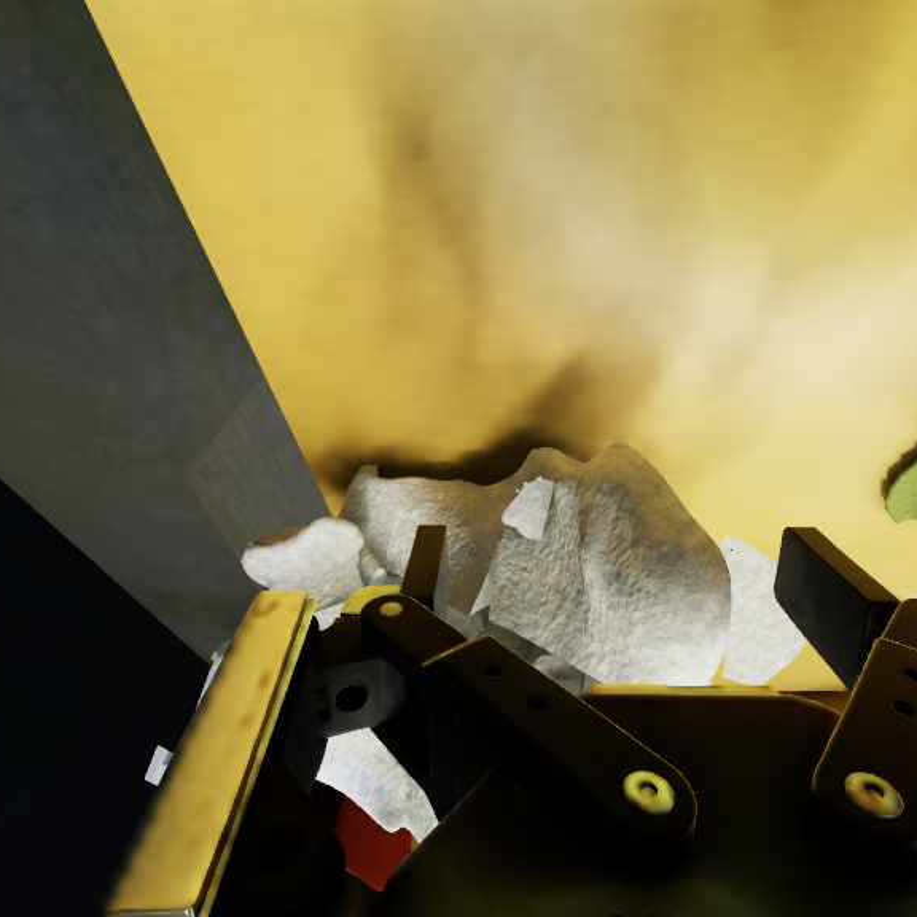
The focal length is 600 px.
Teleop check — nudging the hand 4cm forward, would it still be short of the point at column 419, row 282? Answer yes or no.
yes
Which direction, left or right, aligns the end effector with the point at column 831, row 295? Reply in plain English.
The point at column 831, row 295 is positioned to the gripper's right.
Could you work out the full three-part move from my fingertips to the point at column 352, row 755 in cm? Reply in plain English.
For the tool tip to get to the point at column 352, row 755, move it 8.1cm left, 9.6cm down and 0.9cm forward.
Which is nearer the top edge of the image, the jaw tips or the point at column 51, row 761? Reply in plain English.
The jaw tips are closer to the top edge than the point at column 51, row 761.
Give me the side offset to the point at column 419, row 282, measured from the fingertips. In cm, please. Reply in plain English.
In the left-right direction, the point at column 419, row 282 is displaced from the claw by 5.7cm left.
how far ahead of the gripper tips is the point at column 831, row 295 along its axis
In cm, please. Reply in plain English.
The gripper's remaining advance to be level with the point at column 831, row 295 is 4.8cm.
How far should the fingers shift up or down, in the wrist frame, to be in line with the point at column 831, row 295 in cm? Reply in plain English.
In the wrist camera image, the vertical offset of the point at column 831, row 295 from the gripper's pointing line is 5.8cm up.
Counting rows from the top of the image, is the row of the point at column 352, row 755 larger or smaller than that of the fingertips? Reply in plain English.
The row number is larger for the point at column 352, row 755.
